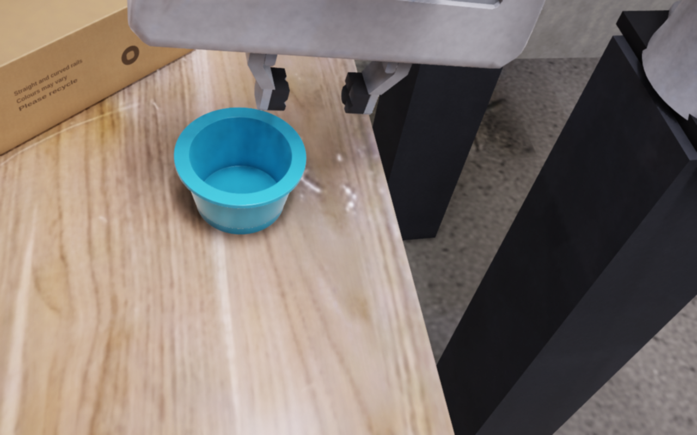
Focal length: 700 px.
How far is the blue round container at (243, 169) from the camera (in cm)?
41.7
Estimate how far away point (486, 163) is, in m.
1.644
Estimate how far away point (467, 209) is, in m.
1.553
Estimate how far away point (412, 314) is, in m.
0.405
